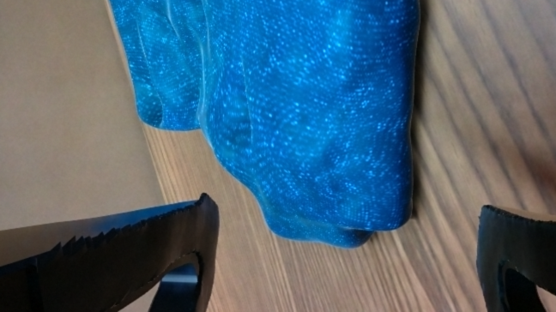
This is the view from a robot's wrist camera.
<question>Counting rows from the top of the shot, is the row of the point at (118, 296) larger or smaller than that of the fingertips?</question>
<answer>larger</answer>
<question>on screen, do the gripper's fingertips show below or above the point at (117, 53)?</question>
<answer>below</answer>
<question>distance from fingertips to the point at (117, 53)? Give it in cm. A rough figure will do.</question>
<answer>38</answer>
